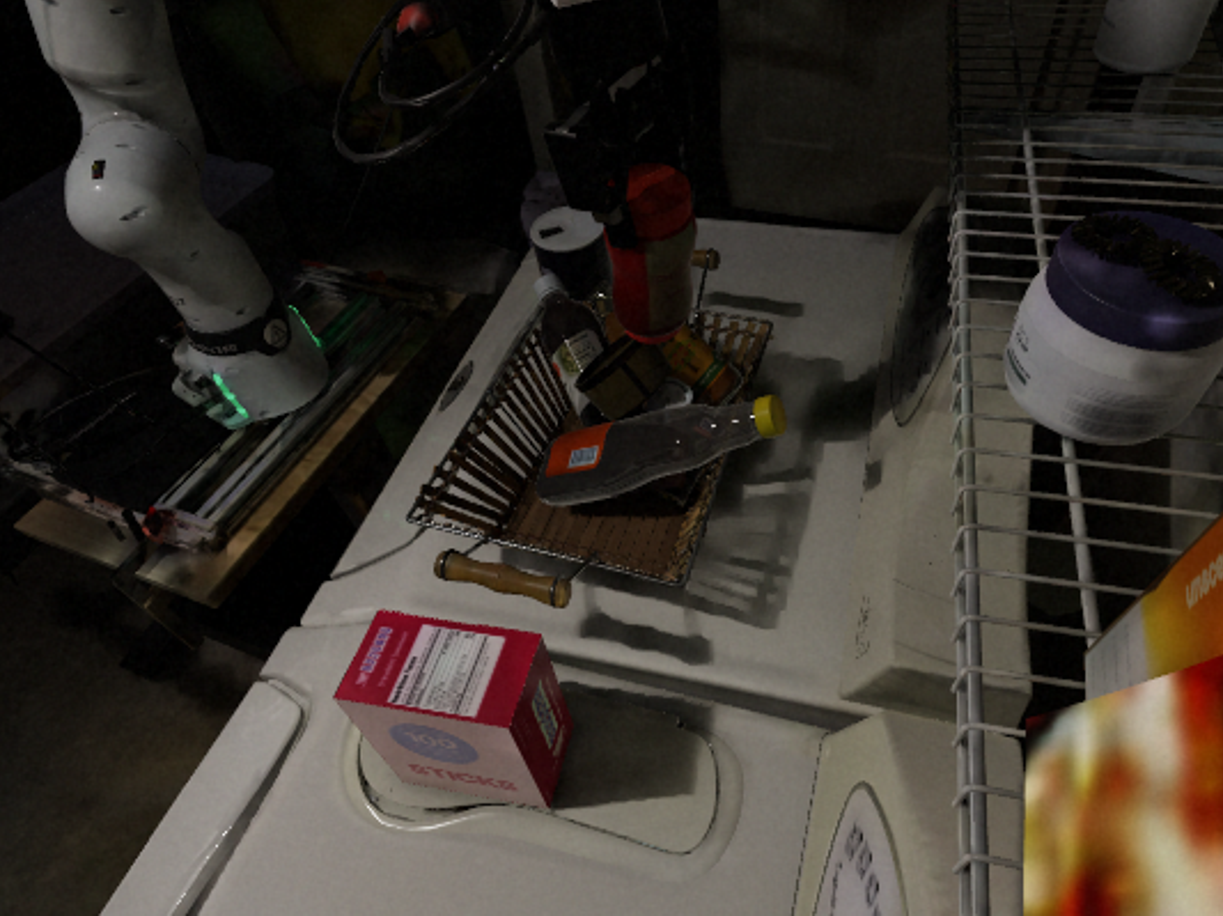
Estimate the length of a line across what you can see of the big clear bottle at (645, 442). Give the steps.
Physical span ≈ 7.0 cm
Edge pixels: (641, 415), (654, 488)
Span in the image = √((654 − 641)² + (488 − 415)²) = 74 px
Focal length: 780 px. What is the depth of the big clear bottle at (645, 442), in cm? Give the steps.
Depth = focal length × physical span / span in the image = 780 × 7.0 / 74 = 73.8 cm
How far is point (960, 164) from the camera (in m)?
0.599
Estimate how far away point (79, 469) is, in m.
1.038
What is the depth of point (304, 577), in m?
1.615
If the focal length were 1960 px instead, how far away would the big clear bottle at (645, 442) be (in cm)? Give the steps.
Depth = focal length × physical span / span in the image = 1960 × 7.0 / 74 = 185.4 cm
